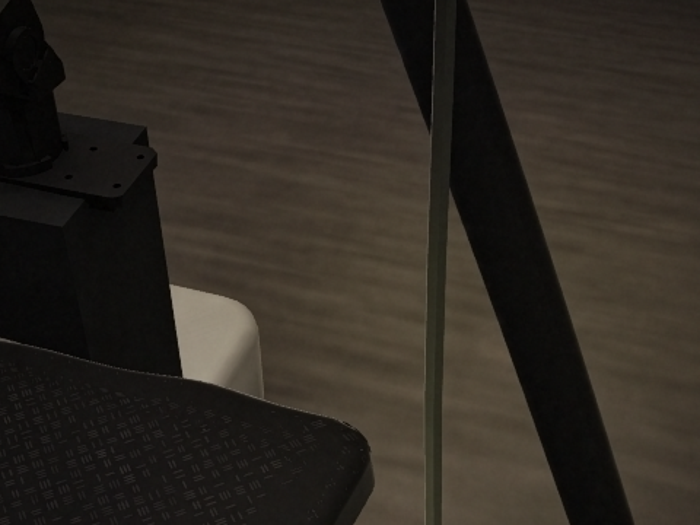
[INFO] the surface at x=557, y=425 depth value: 359 mm.
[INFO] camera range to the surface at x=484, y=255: 329 mm.
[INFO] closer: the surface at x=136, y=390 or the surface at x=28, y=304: The surface at x=136, y=390.
